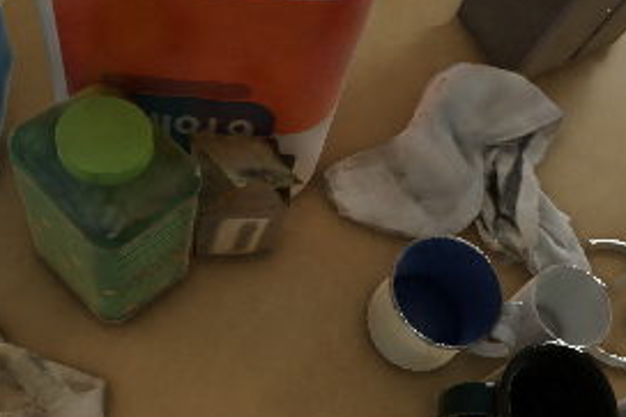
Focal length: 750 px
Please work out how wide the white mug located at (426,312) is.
0.115 m
